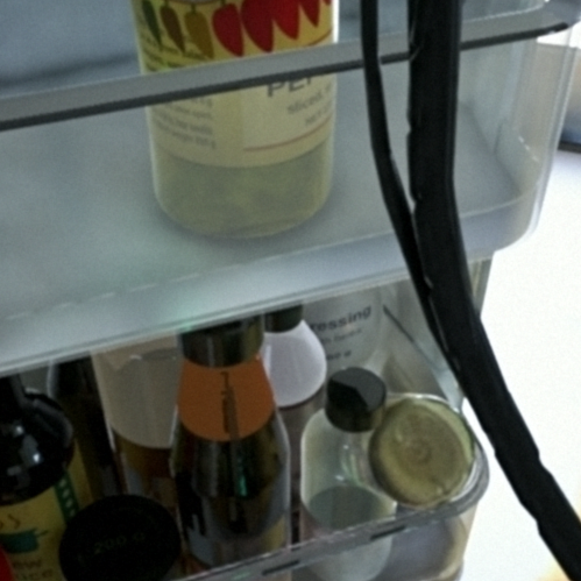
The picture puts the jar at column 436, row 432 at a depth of 44.5 centimetres.
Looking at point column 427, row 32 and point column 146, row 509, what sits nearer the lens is point column 427, row 32.
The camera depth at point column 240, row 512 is 40.8 centimetres.
